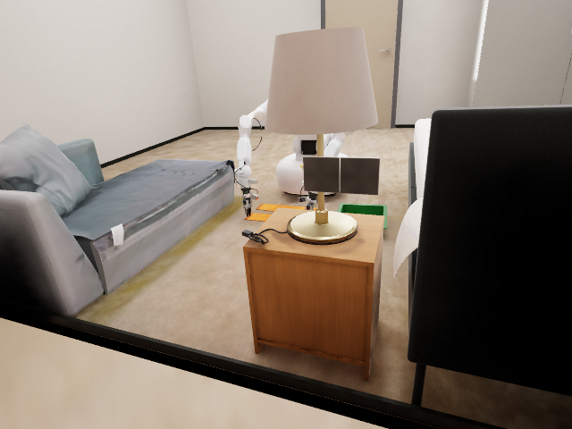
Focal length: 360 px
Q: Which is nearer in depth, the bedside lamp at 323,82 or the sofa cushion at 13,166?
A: In this photo, of the bedside lamp at 323,82 and the sofa cushion at 13,166, the one closer to the camera is the bedside lamp.
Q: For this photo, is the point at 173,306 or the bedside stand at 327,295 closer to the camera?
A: Looking at the point at 173,306 and the bedside stand at 327,295, the camera sits closer to the bedside stand at 327,295.
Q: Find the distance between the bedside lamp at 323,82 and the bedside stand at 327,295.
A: Going straight from the bedside lamp at 323,82 to the bedside stand at 327,295 covers 61.7 centimetres.
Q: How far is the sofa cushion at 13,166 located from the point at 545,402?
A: The straight-line distance between the sofa cushion at 13,166 and the point at 545,402 is 223.3 centimetres.
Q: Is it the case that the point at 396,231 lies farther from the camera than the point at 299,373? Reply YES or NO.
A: YES
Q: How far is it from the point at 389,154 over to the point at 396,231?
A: The estimated distance from the point at 396,231 to the point at 389,154 is 184.2 centimetres.
